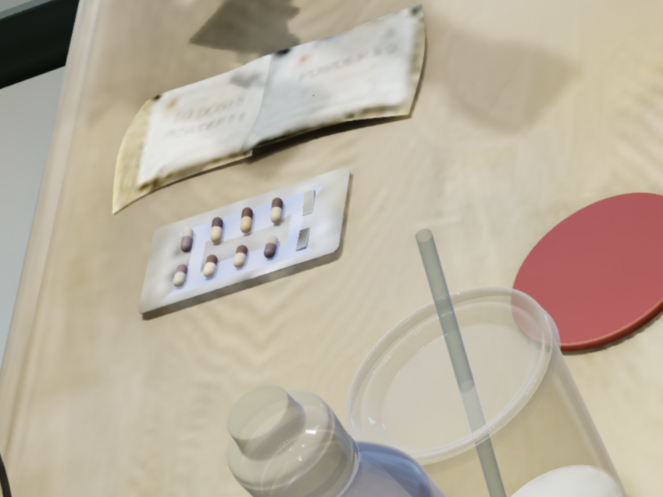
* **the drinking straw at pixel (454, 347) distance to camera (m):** 1.6
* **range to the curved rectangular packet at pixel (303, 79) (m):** 2.0
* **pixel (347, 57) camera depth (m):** 2.0
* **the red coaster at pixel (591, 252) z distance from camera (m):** 1.8
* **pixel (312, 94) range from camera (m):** 1.9
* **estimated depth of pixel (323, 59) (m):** 2.0
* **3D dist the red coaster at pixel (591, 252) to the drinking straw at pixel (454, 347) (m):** 0.2
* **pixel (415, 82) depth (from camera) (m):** 1.9
